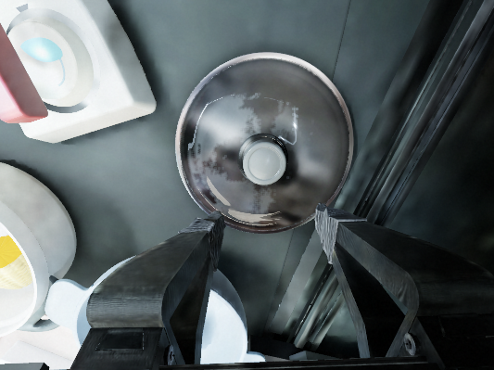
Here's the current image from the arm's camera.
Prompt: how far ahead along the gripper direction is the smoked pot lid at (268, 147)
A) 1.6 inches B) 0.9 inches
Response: A) 1.6 inches

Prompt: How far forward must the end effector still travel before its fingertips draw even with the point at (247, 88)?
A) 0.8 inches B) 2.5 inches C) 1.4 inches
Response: B) 2.5 inches

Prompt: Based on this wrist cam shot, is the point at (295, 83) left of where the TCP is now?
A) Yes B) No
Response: B) No

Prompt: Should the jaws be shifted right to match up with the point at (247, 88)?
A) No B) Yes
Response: A) No

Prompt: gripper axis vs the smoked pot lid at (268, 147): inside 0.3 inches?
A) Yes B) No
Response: B) No

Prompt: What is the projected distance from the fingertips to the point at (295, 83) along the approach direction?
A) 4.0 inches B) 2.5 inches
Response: B) 2.5 inches

